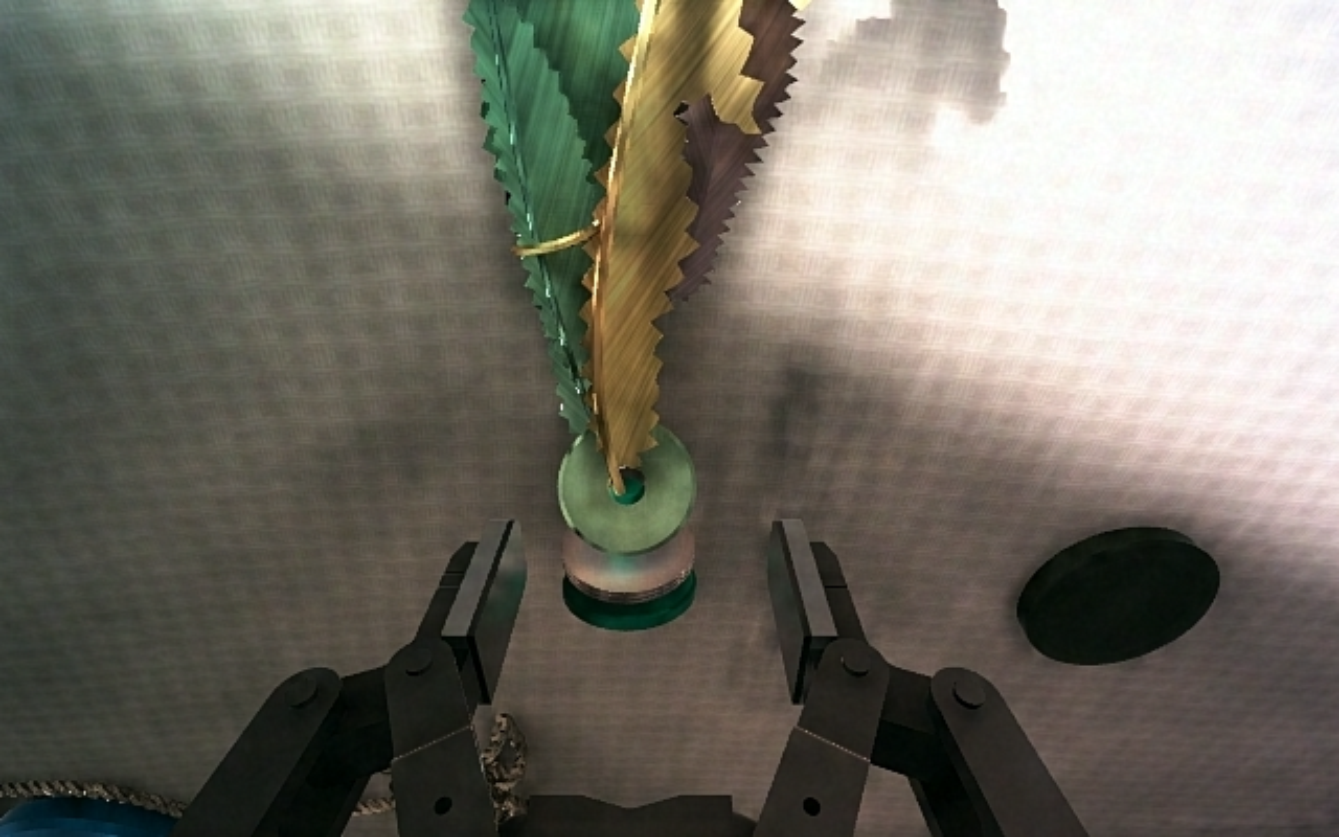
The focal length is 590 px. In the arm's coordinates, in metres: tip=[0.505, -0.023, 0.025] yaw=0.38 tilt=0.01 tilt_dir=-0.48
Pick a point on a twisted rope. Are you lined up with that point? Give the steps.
Twisted rope: pixel (91, 789)
Going straight down, the gripper lands at: (648, 486)
Error right in the picture ≈ -0.240 m
Error up in the picture ≈ -0.156 m
Picture right, in the arm's axes = (cos(yaw), sin(yaw)) = (cos(0.38), sin(0.38)) = (0.929, 0.371)
Picture up, in the arm's axes = (-sin(yaw), cos(yaw)) = (-0.371, 0.929)
Move = error right × picture right + error up × picture up = -0.240 × (0.929, 0.371) + (-0.156) × (-0.371, 0.929) = (-0.165, -0.234) m
Target = tip + move = (0.505, -0.023) + (-0.165, -0.234) = (0.340, -0.257) m
Length of the move = √((-0.165)² + (-0.234)²) = 0.286 m
Lined up (within 0.02 m)? 0.286 ≥ 0.02, so no
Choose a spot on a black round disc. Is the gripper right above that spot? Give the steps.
Black round disc: pixel (1137, 576)
Going straight down, the gripper lands at: (648, 486)
Error right in the picture ≈ 0.152 m
Error up in the picture ≈ -0.031 m
Picture right, in the arm's axes = (cos(yaw), sin(yaw)) = (cos(0.38), sin(0.38)) = (0.929, 0.371)
Picture up, in the arm's axes = (-sin(yaw), cos(yaw)) = (-0.371, 0.929)
Move = error right × picture right + error up × picture up = 0.152 × (0.929, 0.371) + (-0.031) × (-0.371, 0.929) = (0.153, 0.028) m
Target = tip + move = (0.505, -0.023) + (0.153, 0.028) = (0.658, 0.005) m
Length of the move = √(0.153² + 0.028²) = 0.156 m
Lined up (within 0.02 m)? 0.156 ≥ 0.02, so no
